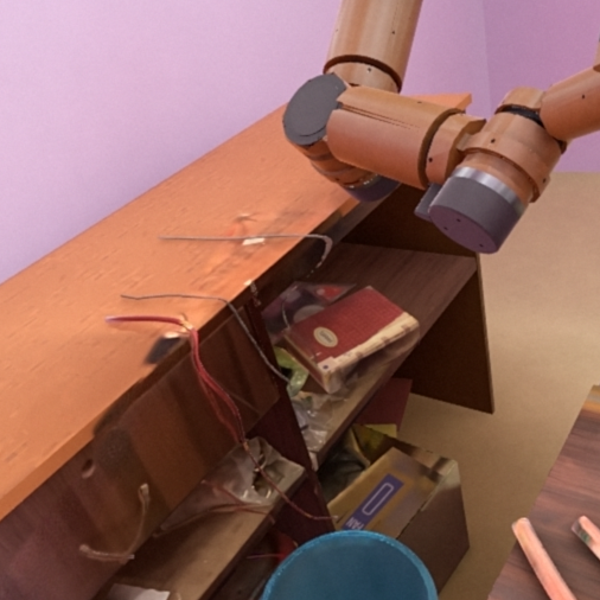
How much more remote from the camera is the red box at pixel x=337, y=355 than the point at x=446, y=115?
0.478 m
How much more remote from the camera is the point at x=357, y=330 than the point at x=420, y=593?
0.155 m
Am I right that the point at x=353, y=574 is closer to the camera than the point at x=447, y=543, or not? True or false?
true
Estimate depth: the point at x=365, y=585.
1.125 m
